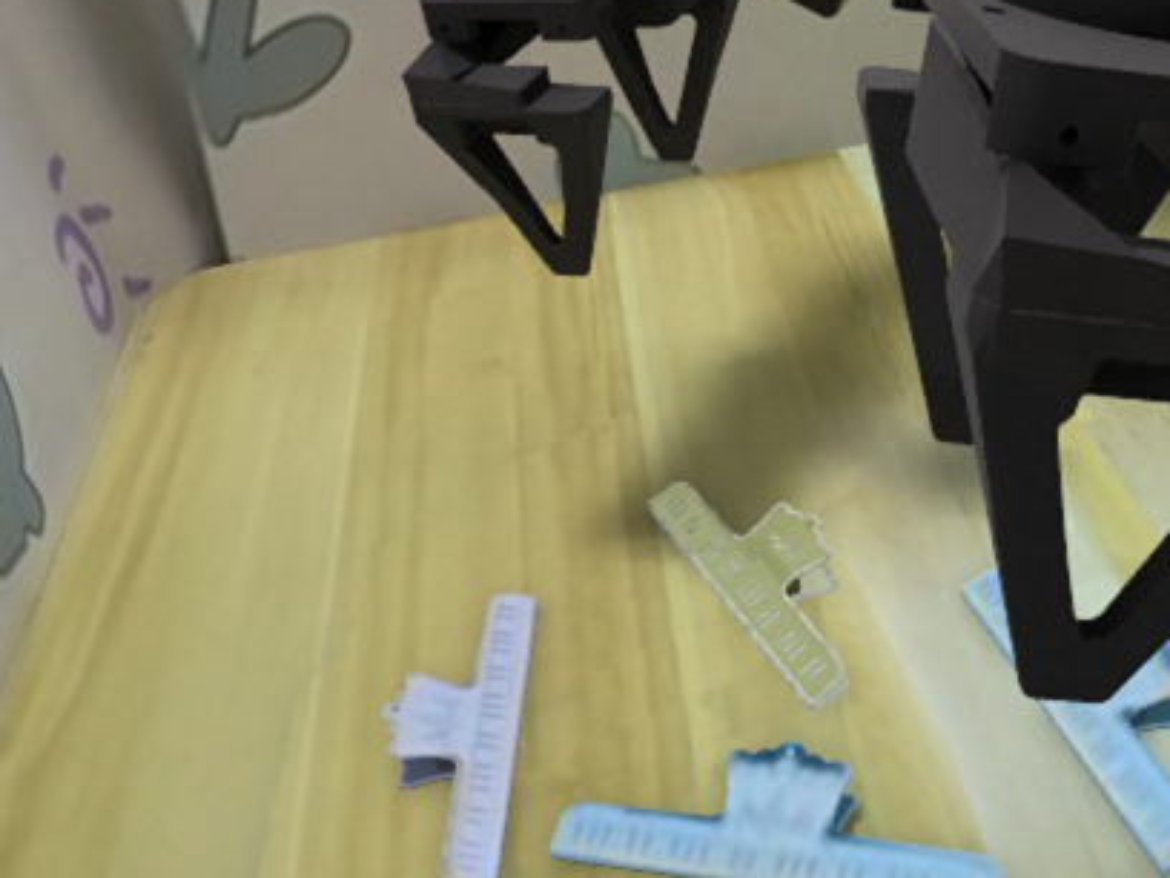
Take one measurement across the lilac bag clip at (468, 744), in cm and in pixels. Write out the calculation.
Physical size ≈ 4.3 cm
Edges: (390, 733), (515, 752)
Size in pixels = √((515 − 390)² + (752 − 733)²) = 126 px
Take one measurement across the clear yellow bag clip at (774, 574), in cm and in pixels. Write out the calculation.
Physical size ≈ 4.6 cm
Edges: (729, 611), (822, 536)
Size in pixels = √((822 − 729)² + (611 − 536)²) = 119 px
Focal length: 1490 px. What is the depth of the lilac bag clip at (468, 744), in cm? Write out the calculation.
Distance = focal length × physical size / size in pixels = 1490 × 4.3 / 126 = 50.8 cm
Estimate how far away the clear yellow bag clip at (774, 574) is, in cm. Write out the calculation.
Distance = focal length × physical size / size in pixels = 1490 × 4.6 / 119 = 57.6 cm
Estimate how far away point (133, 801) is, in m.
0.53
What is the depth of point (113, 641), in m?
0.61
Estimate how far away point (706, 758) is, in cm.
51.2
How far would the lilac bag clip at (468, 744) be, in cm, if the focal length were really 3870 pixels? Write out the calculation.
Distance = focal length × physical size / size in pixels = 3870 × 4.3 / 126 = 132.1 cm
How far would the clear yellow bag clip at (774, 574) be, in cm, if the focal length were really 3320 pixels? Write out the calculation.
Distance = focal length × physical size / size in pixels = 3320 × 4.6 / 119 = 128.3 cm
